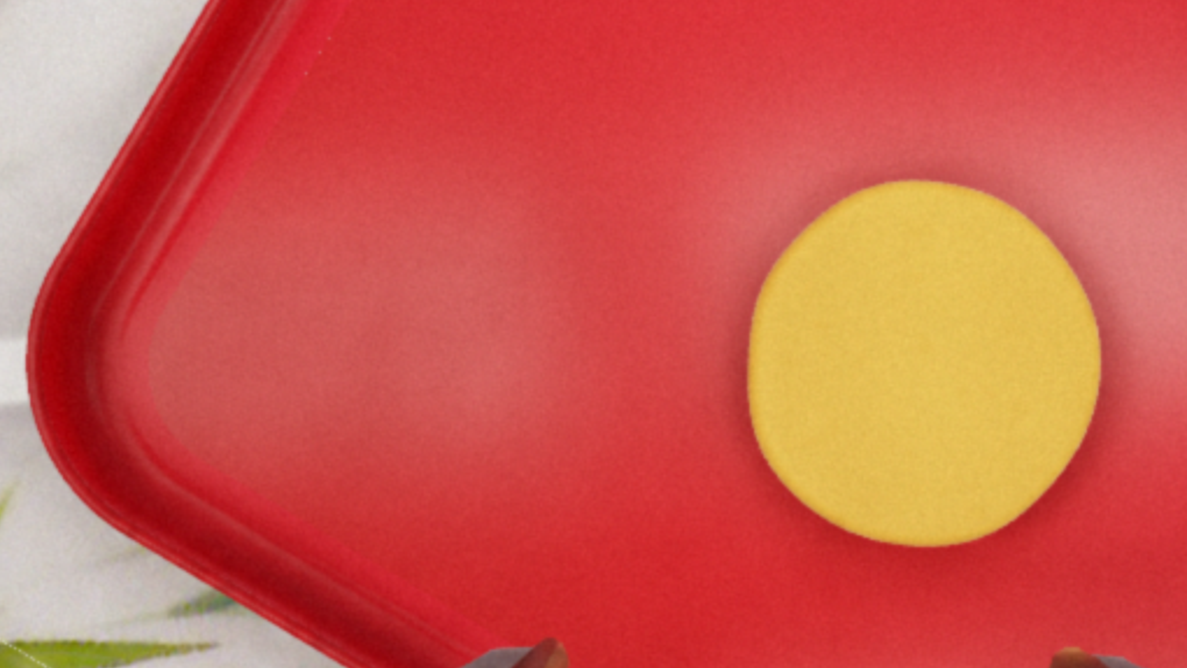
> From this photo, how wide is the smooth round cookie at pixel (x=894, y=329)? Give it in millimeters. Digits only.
43
